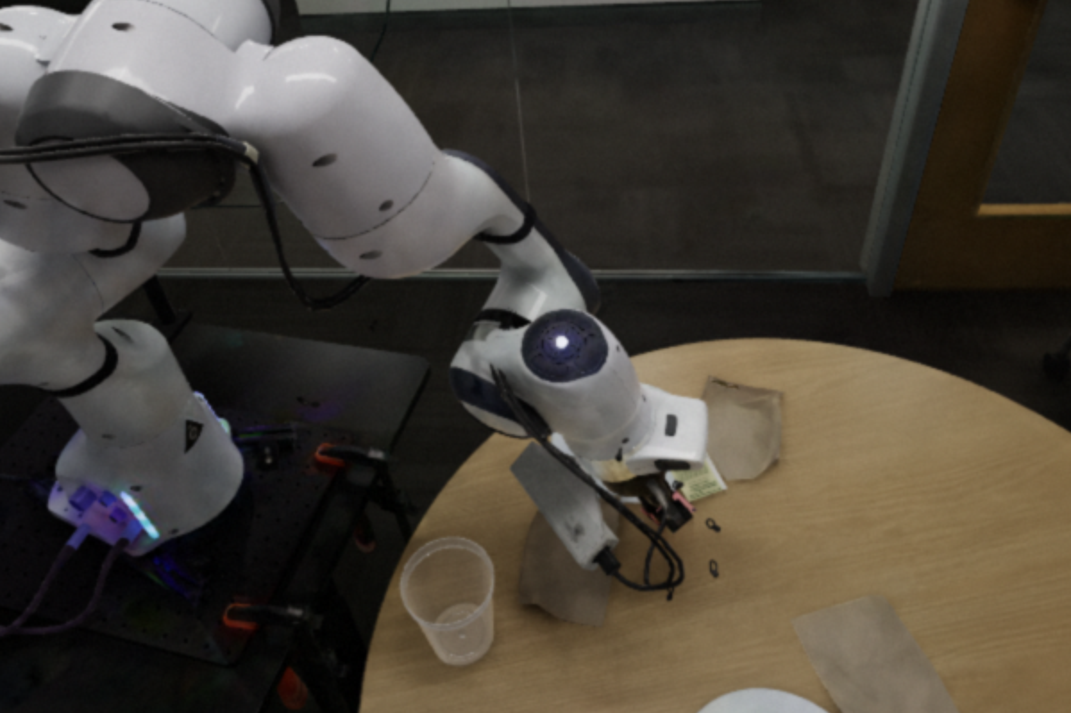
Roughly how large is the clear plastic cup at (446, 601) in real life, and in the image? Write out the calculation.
Physical span ≈ 12.6 cm
Opposite edges: (446, 538), (446, 662)
Span in the image = 662 − 538 = 124 px
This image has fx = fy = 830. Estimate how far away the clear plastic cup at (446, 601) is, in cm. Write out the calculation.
Distance = focal length × physical span ÷ span in the image = 830 × 12.6 ÷ 124 = 84.3 cm
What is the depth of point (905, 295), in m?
2.254
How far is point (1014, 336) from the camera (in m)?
2.110
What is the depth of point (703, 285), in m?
2.351
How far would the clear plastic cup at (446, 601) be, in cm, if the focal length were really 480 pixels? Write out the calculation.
Distance = focal length × physical span ÷ span in the image = 480 × 12.6 ÷ 124 = 48.8 cm
